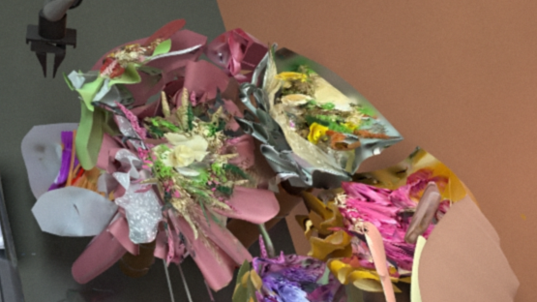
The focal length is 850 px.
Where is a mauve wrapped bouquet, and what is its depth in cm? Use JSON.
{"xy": [199, 153], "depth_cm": 190.1}
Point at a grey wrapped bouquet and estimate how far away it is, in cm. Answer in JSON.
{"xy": [311, 147], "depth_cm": 166.6}
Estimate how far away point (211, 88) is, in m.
1.90
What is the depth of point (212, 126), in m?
1.92
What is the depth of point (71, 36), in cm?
177.2
